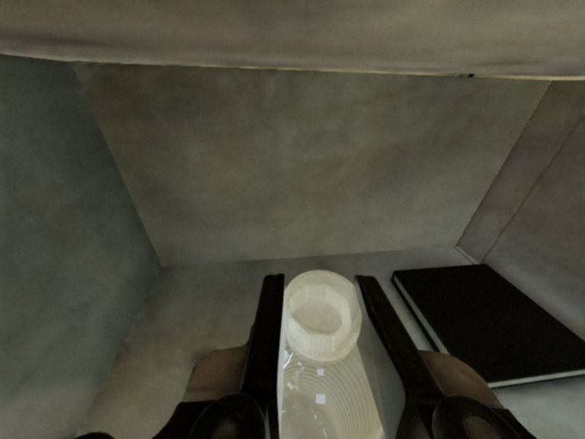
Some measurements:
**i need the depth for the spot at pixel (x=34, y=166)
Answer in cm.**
16.4

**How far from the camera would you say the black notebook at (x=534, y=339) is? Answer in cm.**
23.7

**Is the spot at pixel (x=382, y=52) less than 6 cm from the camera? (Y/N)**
N

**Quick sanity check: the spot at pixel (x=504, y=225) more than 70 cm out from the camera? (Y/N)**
N

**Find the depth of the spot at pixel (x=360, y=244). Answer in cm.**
38.4

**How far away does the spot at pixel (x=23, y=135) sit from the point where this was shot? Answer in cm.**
15.7

